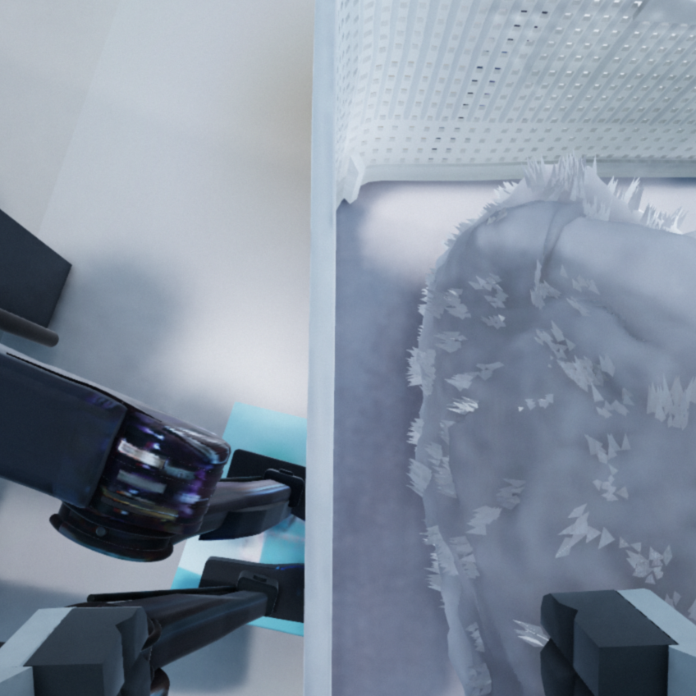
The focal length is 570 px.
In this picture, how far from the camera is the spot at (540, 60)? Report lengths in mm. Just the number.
167

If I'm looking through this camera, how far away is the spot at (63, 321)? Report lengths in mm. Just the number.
937

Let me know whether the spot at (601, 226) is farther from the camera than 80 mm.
Yep

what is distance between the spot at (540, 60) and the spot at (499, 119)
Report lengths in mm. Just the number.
26

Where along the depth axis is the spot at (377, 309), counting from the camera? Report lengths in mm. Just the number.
212

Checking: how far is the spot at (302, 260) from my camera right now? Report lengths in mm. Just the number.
997

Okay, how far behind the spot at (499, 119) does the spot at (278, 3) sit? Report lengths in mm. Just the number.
871

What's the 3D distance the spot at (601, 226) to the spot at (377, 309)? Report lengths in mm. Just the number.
89

